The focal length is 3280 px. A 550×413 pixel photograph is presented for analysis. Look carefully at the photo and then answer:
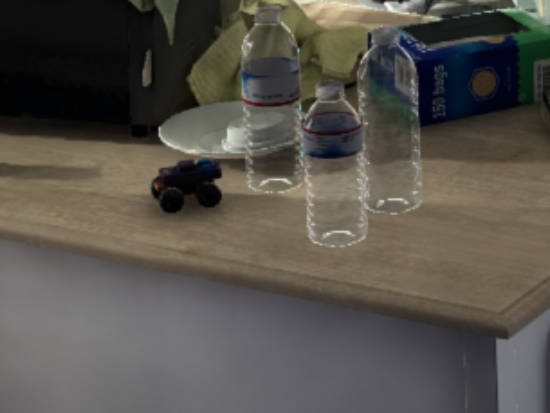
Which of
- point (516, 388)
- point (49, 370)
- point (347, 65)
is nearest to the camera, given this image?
point (516, 388)

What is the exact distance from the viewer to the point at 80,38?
3710mm

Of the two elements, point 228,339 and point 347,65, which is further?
point 347,65

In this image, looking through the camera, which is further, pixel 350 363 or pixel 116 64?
pixel 116 64

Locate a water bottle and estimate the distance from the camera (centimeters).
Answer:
[339, 224], 339.1 centimeters

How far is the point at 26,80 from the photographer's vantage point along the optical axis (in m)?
3.746

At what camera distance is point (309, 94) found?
381.8cm

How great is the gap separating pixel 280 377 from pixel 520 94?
0.529 meters

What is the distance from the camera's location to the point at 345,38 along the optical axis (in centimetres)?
391.2

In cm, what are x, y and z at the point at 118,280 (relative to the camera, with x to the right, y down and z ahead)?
(-16.8, 7.9, 351.2)

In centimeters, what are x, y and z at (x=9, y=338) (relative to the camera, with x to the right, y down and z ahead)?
(-29.4, 14.6, 363.1)

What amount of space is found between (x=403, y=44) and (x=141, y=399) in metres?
0.528

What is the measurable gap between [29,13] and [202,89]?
0.221m

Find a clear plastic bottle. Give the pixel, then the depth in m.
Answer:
(278, 127), 3.526 m

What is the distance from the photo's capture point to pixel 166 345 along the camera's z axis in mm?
3505

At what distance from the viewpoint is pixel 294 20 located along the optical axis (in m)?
3.903

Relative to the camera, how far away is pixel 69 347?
3.585m

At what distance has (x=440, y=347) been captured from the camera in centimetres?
330.1

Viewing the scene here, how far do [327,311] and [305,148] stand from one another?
0.554 feet
